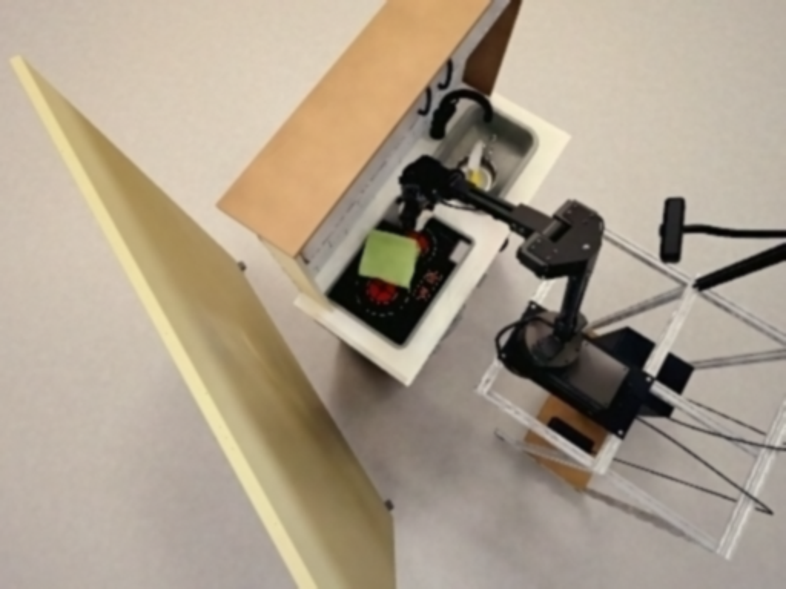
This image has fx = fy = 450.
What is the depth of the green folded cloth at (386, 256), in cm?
91.7
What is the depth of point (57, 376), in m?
1.522
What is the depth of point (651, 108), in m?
1.798
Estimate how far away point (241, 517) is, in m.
1.421
